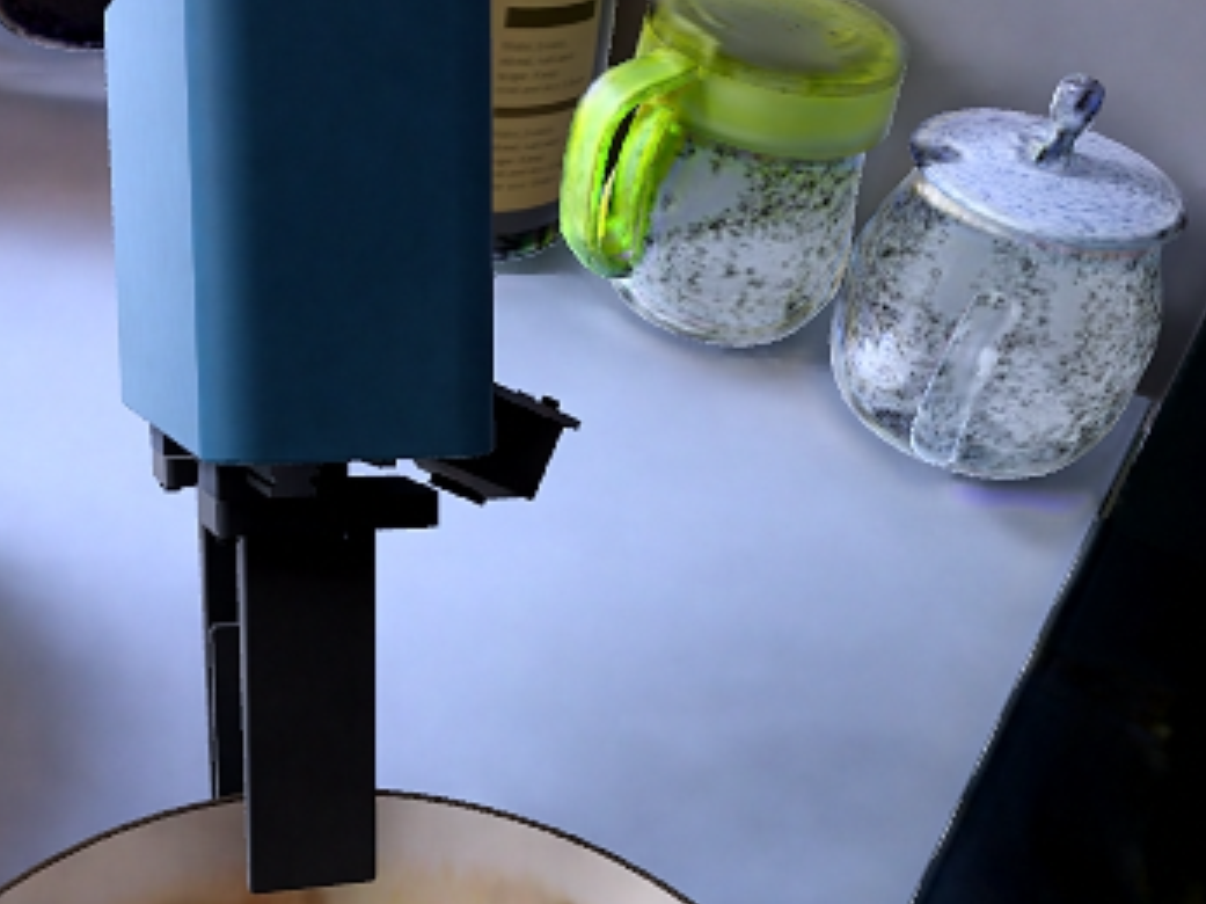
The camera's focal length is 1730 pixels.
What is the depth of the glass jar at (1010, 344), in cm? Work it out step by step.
Real size ≈ 9.3 cm
Opposite edges: (839, 288), (1136, 386)
Apparent size = √((1136 - 839)² + (386 - 288)²) = 313 px
Depth = focal length × real size / apparent size = 1730 × 9.3 / 313 = 51.4 cm
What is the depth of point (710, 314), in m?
0.562
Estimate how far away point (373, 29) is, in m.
0.253
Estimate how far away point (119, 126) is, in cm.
35.0
